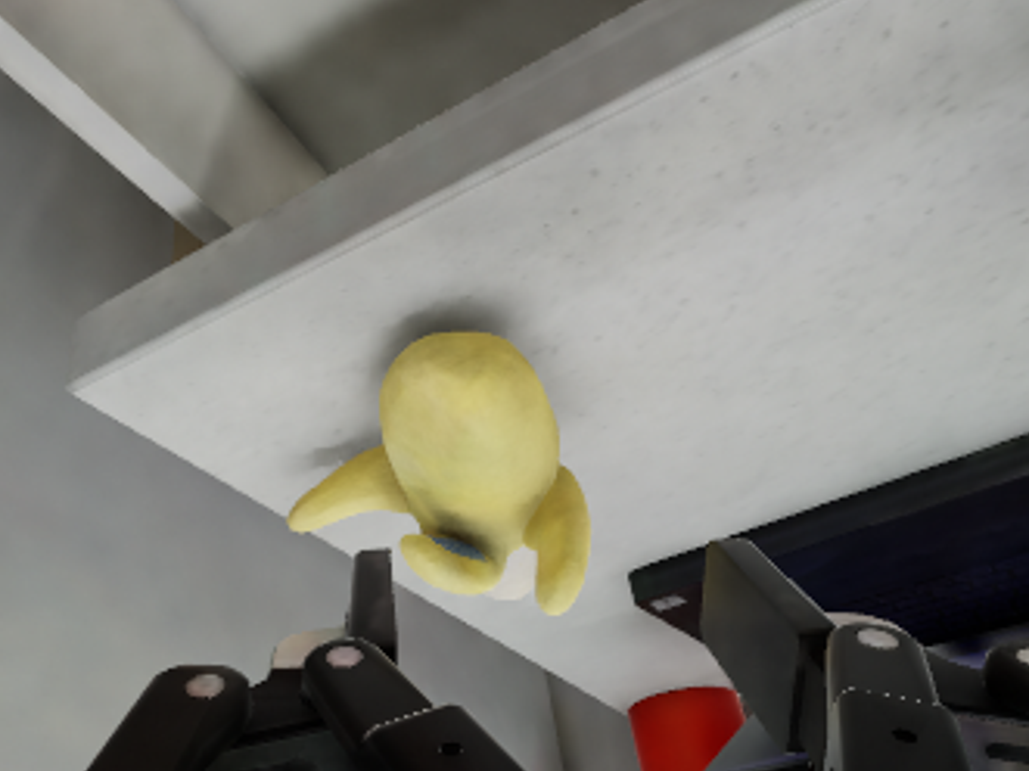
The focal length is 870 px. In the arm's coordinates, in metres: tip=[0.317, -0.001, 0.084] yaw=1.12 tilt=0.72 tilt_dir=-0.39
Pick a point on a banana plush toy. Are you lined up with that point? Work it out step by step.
Banana plush toy: at (477, 458)
Spot straight below the gripper: (470, 198)
Gap right in the image ~ -0.002 m
Gap up in the image ~ -0.050 m
Image right, in the arm's axes = (cos(yaw), sin(yaw)) = (cos(1.12), sin(1.12)) = (0.436, 0.900)
Image up, in the arm's axes = (-sin(yaw), cos(yaw)) = (-0.900, 0.436)
Move = gap right * image right + gap up * image up = -0.002 * (0.436, 0.900) + (-0.050) * (-0.900, 0.436) = (0.044, -0.024) m
Goal = tip + move = (0.317, -0.001) + (0.044, -0.024) = (0.361, -0.025) m
Length of the move = sqrt(0.044**2 + (-0.024)**2) = 0.050 m
Lined up (within 0.02 m)? 0.050 >= 0.02, so no
